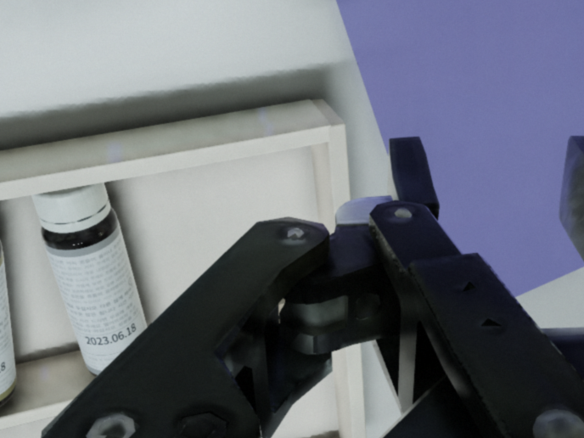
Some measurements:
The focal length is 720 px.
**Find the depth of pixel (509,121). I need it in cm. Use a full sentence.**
Pixel (509,121) is at a depth of 26.6 centimetres.

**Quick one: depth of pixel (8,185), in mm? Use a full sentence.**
Measured from the camera, pixel (8,185) is 211 millimetres away.

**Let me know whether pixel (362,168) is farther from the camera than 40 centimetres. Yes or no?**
no

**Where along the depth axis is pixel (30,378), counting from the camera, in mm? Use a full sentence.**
The range from the camera to pixel (30,378) is 270 millimetres.

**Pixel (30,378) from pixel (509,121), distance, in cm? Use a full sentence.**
A straight line from pixel (30,378) to pixel (509,121) would be 20.1 centimetres long.

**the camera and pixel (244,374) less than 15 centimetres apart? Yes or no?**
yes

